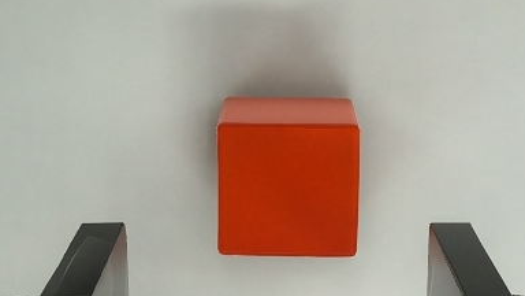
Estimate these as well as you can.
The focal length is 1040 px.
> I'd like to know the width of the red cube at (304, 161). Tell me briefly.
The physical width of the red cube at (304, 161) comes out to 2.9 centimeters.
